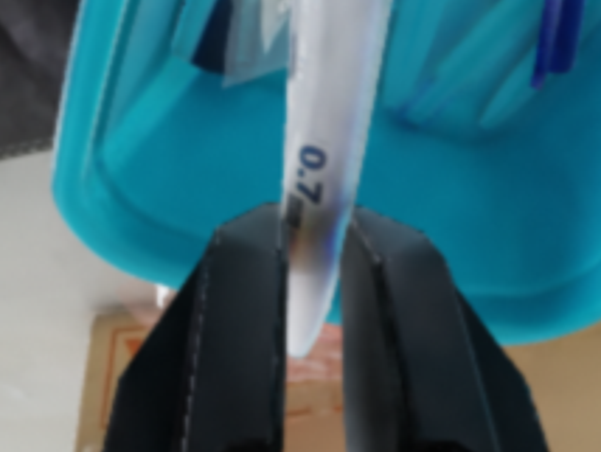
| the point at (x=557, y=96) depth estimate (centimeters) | 19.9 |
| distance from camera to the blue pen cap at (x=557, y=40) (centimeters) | 17.8 |
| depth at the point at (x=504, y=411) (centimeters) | 6.7 |
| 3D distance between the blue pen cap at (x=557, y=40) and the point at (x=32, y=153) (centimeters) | 16.8 |
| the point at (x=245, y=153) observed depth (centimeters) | 18.5 |
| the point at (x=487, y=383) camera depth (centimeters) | 7.0 |
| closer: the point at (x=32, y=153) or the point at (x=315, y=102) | point at (x=315, y=102) |
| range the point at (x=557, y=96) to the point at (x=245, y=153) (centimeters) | 9.3 |
